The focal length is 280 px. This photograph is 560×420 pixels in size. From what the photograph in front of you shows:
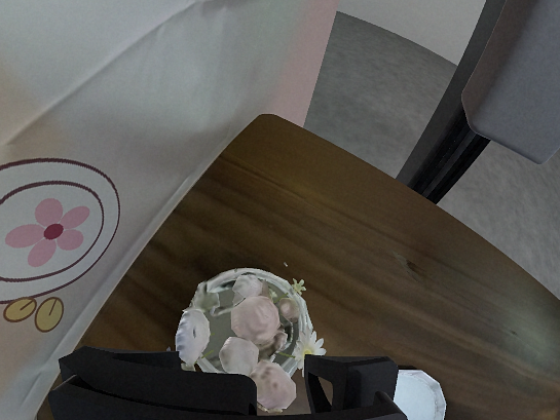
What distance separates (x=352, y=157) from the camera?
1.251 feet

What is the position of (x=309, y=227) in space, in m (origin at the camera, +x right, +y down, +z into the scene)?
(0.035, 0.021, 0.325)

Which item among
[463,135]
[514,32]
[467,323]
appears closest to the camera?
[514,32]

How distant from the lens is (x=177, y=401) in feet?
0.196

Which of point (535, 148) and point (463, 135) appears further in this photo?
point (463, 135)

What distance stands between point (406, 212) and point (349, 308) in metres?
0.152

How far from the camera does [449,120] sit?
0.438m

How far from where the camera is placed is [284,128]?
40.2 centimetres

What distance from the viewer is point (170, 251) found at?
300mm

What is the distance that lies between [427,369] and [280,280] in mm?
214

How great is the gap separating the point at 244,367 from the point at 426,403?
0.237 metres

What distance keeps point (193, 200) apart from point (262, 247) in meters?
0.107

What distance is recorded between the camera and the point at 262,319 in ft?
0.532

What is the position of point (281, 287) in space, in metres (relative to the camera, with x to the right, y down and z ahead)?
(0.001, 0.059, 0.208)

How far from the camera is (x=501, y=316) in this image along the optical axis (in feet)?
0.891

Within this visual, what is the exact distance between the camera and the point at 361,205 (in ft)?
1.125

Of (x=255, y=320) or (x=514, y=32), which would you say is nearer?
(x=255, y=320)

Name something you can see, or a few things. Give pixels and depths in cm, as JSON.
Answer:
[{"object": "white pot", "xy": [264, 344], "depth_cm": 16.5}]
